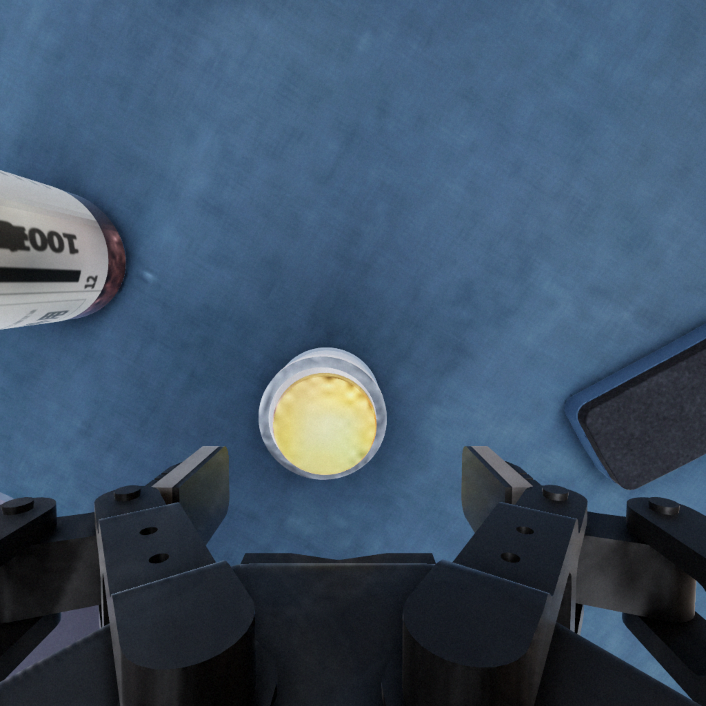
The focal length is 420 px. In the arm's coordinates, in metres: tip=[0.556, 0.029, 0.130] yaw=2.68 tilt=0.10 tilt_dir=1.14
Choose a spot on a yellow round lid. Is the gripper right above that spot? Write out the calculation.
Yellow round lid: at (320, 421)
Spot straight below the gripper: (347, 417)
Offset right in the image ≈ -0.011 m
Offset up in the image ≈ -0.002 m
Image right, in the arm's axes = (cos(yaw), sin(yaw)) = (cos(2.68), sin(2.68)) = (-0.895, 0.445)
Image up, in the arm's axes = (-sin(yaw), cos(yaw)) = (-0.445, -0.895)
Move = offset right · image right + offset up · image up = -0.011 · (-0.895, 0.445) + (-0.002) · (-0.445, -0.895) = (0.011, -0.003) m
Goal = tip + move = (0.556, 0.029) + (0.011, -0.003) = (0.567, 0.026) m
Distance to move = √(0.011² + (-0.003)²) = 0.011 m
Lined up (within 0.02 m)? 0.011 < 0.02, so yes
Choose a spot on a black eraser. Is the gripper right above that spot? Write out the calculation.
Black eraser: at (664, 413)
Spot straight below the gripper: (347, 417)
Offset right in the image ≈ 0.162 m
Offset up in the image ≈ -0.005 m
Image right, in the arm's axes = (cos(yaw), sin(yaw)) = (cos(2.68), sin(2.68)) = (-0.895, 0.445)
Image up, in the arm's axes = (-sin(yaw), cos(yaw)) = (-0.445, -0.895)
Move = offset right · image right + offset up · image up = 0.162 · (-0.895, 0.445) + (-0.005) · (-0.445, -0.895) = (-0.143, 0.077) m
Goal = tip + move = (0.556, 0.029) + (-0.143, 0.077) = (0.413, 0.106) m
Distance to move = √((-0.143)² + 0.077²) = 0.162 m
Lined up (within 0.02 m)? 0.162 ≥ 0.02, so no
